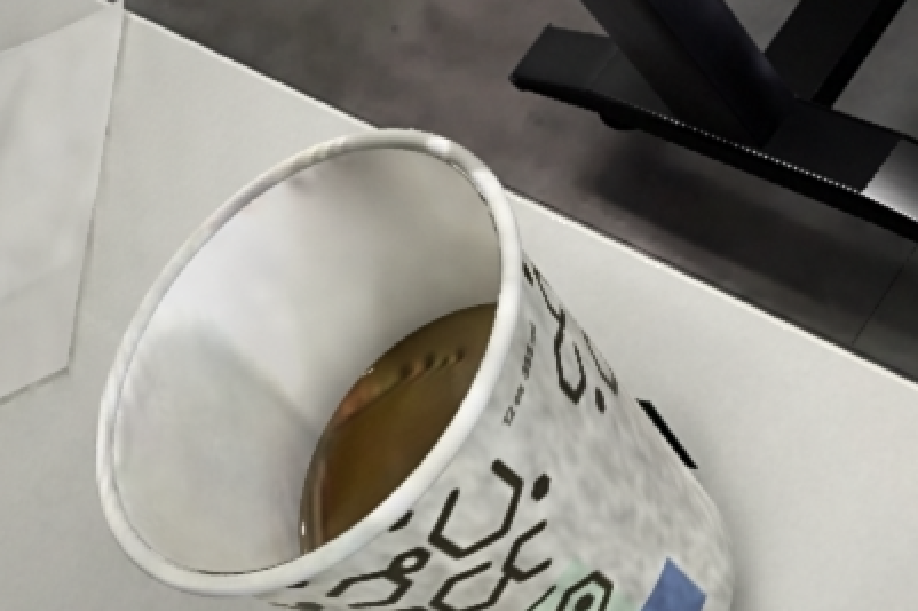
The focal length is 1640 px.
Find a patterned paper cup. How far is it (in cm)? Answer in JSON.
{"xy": [314, 399], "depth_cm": 33.8}
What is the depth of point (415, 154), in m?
0.298
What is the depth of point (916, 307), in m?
1.389
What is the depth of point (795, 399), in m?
0.364
